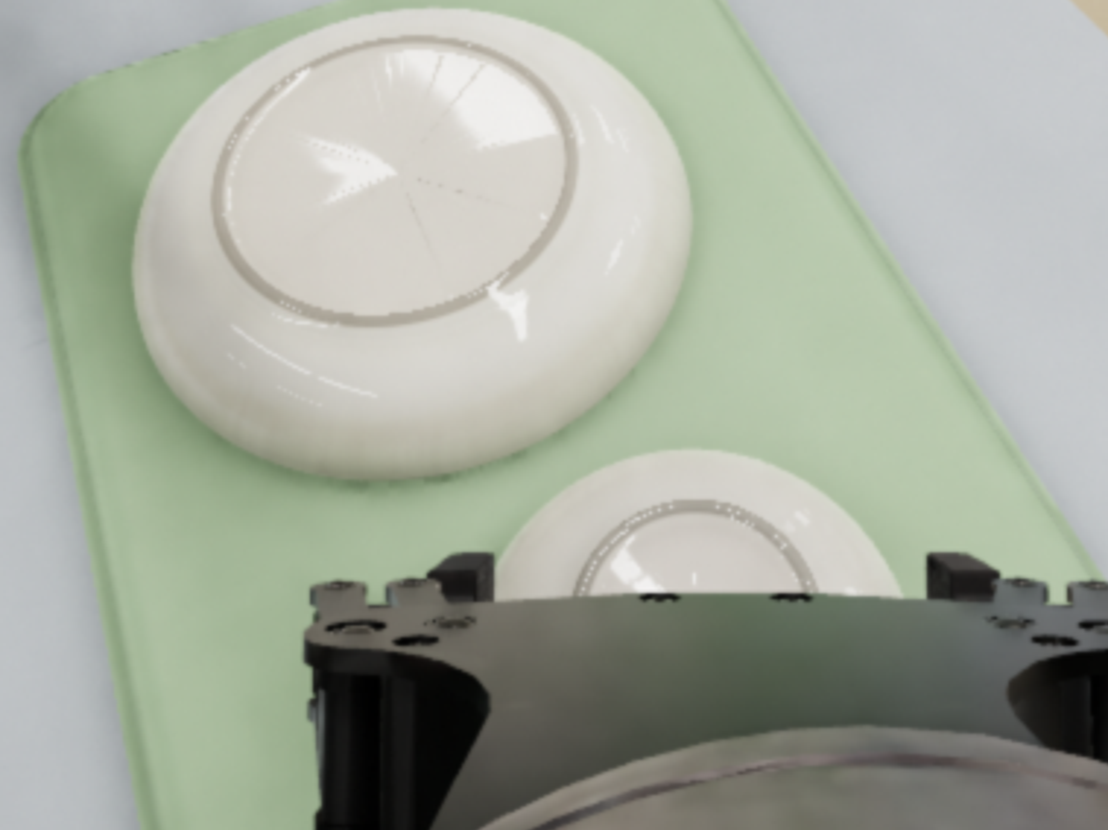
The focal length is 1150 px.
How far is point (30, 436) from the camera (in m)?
0.35
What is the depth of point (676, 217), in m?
0.36
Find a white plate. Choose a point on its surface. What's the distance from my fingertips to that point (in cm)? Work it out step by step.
Where the fingertips would meet: pixel (711, 608), depth ≈ 18.7 cm
White plate: pixel (375, 284), depth ≈ 33.1 cm
Ahead = object depth − fingertip depth = 33.1 − 18.7 = 14.4 cm
Right of the fingertips ≈ -9.2 cm
Down from the fingertips ≈ -5.3 cm
Straight-line distance = √(ahead² + right² + down²) = √(14.4² + (-9.2)² + (-5.3)²) = 17.9 cm
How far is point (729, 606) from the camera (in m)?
0.13
